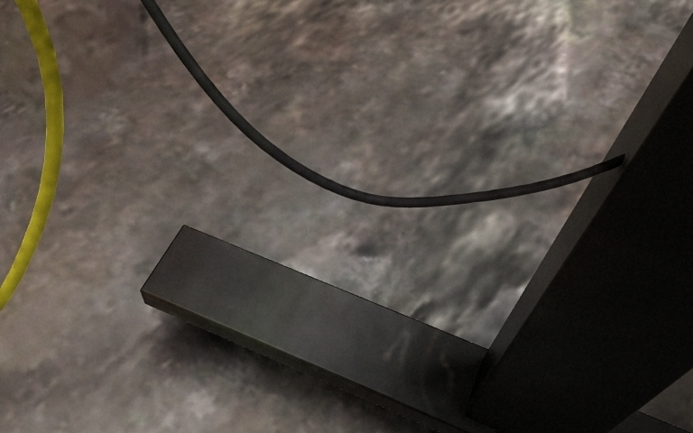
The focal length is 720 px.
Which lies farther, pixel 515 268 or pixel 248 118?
pixel 248 118

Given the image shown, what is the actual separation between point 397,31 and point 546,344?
55.6 centimetres

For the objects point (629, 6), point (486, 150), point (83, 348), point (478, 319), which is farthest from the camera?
point (629, 6)

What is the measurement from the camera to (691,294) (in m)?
0.309

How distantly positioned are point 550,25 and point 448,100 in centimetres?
19.1

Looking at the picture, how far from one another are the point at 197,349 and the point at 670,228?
443 millimetres

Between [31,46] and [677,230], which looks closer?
[677,230]

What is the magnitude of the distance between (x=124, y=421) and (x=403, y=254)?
0.290 meters

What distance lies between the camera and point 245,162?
738mm

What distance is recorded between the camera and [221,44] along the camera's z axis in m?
0.829

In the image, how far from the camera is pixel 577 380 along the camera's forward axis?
40.9cm

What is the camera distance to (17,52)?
802mm

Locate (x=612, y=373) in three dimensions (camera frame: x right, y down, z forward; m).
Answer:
(0.144, 0.085, 0.388)

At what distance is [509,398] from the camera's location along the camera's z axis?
0.463 meters

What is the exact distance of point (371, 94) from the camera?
0.802 meters

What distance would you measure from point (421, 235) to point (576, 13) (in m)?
0.399

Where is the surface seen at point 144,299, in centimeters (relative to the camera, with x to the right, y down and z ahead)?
(-16.0, 6.6, 56.8)

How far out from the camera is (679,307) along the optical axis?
1.048 ft

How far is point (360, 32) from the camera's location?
0.856 m

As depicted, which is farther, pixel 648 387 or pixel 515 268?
pixel 515 268

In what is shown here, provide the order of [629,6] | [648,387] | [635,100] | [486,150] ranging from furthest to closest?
[629,6] → [635,100] → [486,150] → [648,387]

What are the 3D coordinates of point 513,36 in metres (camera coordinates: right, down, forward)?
(0.203, -0.219, 0.869)

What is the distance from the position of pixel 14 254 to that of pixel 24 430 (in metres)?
0.169
